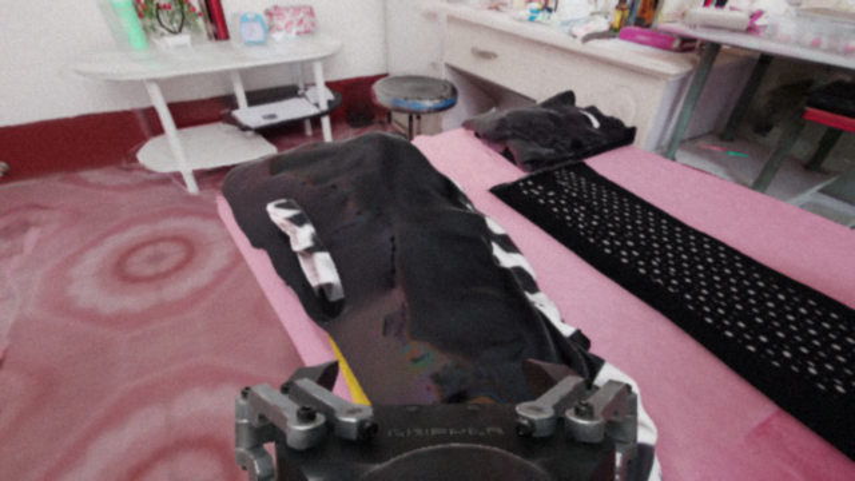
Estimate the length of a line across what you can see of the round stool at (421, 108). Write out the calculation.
True size ≈ 26.2 cm
Opposite edges: (381, 108), (452, 108)
Apparent size = 452 - 381 = 71 px
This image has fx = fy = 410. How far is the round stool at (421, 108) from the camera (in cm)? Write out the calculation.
Distance = focal length × true size / apparent size = 410 × 26.2 / 71 = 151.3 cm
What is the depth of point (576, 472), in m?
0.100
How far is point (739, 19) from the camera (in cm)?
76.0
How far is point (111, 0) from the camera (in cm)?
142.6
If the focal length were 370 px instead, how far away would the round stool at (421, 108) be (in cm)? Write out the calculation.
Distance = focal length × true size / apparent size = 370 × 26.2 / 71 = 136.5 cm
